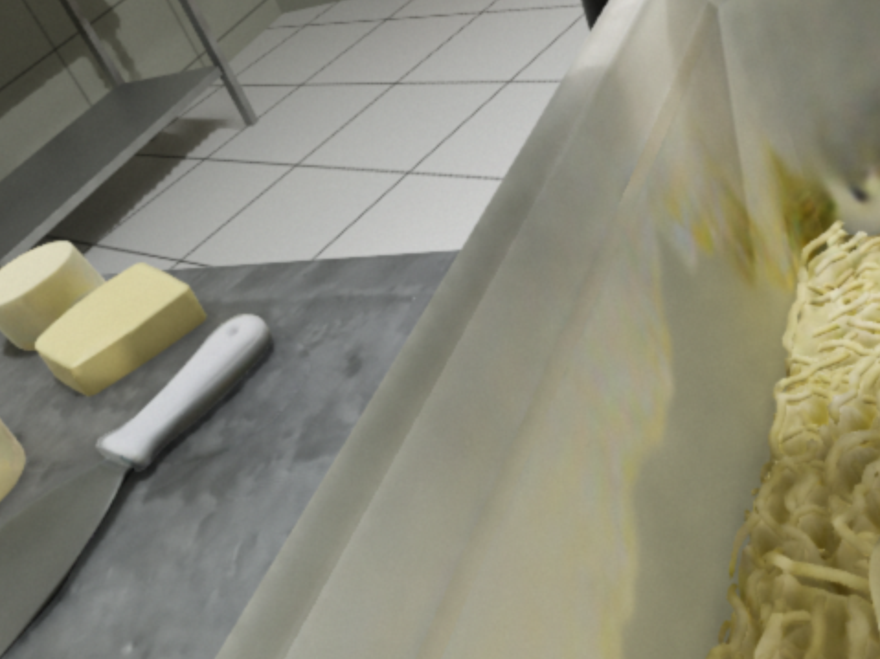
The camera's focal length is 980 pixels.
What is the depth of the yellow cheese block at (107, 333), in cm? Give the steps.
True size ≈ 9.7 cm
Edges: (51, 371), (185, 282)
Size in pixels = sqrt((185 - 51)^2 + (371 - 282)^2) = 161 px
Depth = focal length * true size / size in pixels = 980 * 9.7 / 161 = 59.0 cm
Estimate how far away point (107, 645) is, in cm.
42.1
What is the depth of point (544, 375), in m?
0.208
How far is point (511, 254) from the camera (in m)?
0.205
